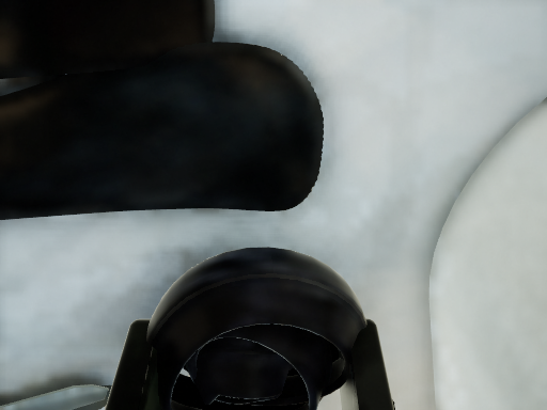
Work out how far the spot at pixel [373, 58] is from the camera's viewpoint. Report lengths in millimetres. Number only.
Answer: 131
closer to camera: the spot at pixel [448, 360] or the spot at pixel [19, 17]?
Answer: spot at pixel [19, 17]
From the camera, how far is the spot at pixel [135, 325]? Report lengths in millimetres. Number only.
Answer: 135
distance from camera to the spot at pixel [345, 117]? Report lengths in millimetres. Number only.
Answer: 137
